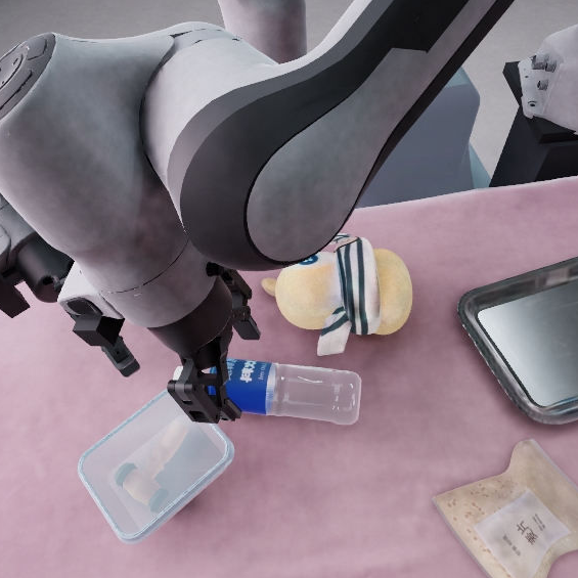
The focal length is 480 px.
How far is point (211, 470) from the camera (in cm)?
48.2
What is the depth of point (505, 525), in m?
0.46
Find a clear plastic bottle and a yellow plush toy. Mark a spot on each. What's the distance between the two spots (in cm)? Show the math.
Clear plastic bottle: at (287, 383), depth ≈ 52.0 cm
Yellow plush toy: at (365, 295), depth ≈ 53.4 cm
Difference in the image plane ≈ 13.0 cm
Depth difference = 53.4 - 52.0 = 1.4 cm
Straight-line distance = sqrt(difference in the image plane^2 + depth difference^2) = sqrt(13.0^2 + 1.4^2) = 13.1 cm
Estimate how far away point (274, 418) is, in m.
0.56
